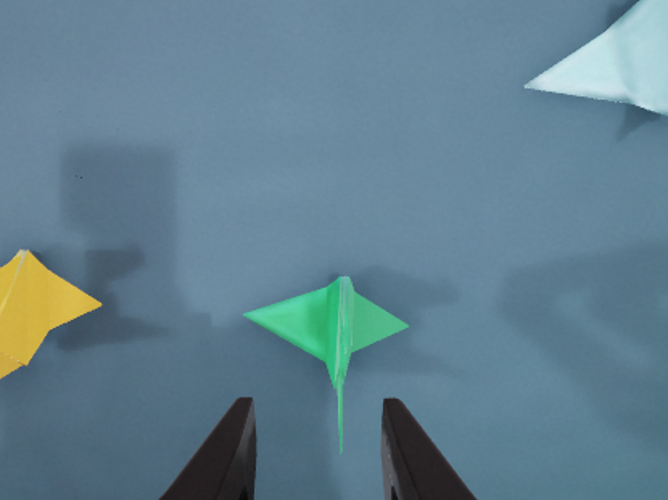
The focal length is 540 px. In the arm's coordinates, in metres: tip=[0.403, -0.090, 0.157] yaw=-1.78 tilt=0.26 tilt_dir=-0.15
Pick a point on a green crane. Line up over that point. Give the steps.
Green crane: at (332, 309)
Spot straight below the gripper: (321, 299)
Error right in the picture ≈ 0.003 m
Error up in the picture ≈ -0.001 m
Picture right, in the arm's axes = (cos(yaw), sin(yaw)) = (cos(-1.78), sin(-1.78)) = (-0.208, -0.978)
Picture up, in the arm's axes = (-sin(yaw), cos(yaw)) = (0.978, -0.208)
Move = error right × picture right + error up × picture up = 0.003 × (-0.208, -0.978) + (-0.001) × (0.978, -0.208) = (-0.002, -0.003) m
Target = tip + move = (0.403, -0.090) + (-0.002, -0.003) = (0.401, -0.093) m
Distance to move = √((-0.002)² + (-0.003)²) = 0.004 m
Lined up already (within 0.02 m)? 0.004 < 0.02, so yes
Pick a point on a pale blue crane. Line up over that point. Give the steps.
Pale blue crane: at (647, 61)
Spot straight below the gripper: (321, 299)
Error right in the picture ≈ 0.092 m
Error up in the picture ≈ 0.072 m
Picture right, in the arm's axes = (cos(yaw), sin(yaw)) = (cos(-1.78), sin(-1.78)) = (-0.208, -0.978)
Picture up, in the arm's axes = (-sin(yaw), cos(yaw)) = (0.978, -0.208)
Move = error right × picture right + error up × picture up = 0.092 × (-0.208, -0.978) + 0.072 × (0.978, -0.208) = (0.051, -0.105) m
Target = tip + move = (0.403, -0.090) + (0.051, -0.105) = (0.454, -0.195) m
Distance to move = √(0.051² + (-0.105)²) = 0.117 m
Lined up already (within 0.02 m)? 0.117 ≥ 0.02, so no
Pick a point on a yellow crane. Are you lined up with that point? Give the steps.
Yellow crane: at (16, 307)
Spot straight below the gripper: (321, 299)
Error right in the picture ≈ -0.093 m
Error up in the picture ≈ 0.002 m
Picture right, in the arm's axes = (cos(yaw), sin(yaw)) = (cos(-1.78), sin(-1.78)) = (-0.208, -0.978)
Picture up, in the arm's axes = (-sin(yaw), cos(yaw)) = (0.978, -0.208)
Move = error right × picture right + error up × picture up = -0.093 × (-0.208, -0.978) + 0.002 × (0.978, -0.208) = (0.021, 0.091) m
Target = tip + move = (0.403, -0.090) + (0.021, 0.091) = (0.424, 0.001) m
Distance to move = √(0.021² + 0.091²) = 0.093 m
Lined up (within 0.02 m)? 0.093 ≥ 0.02, so no
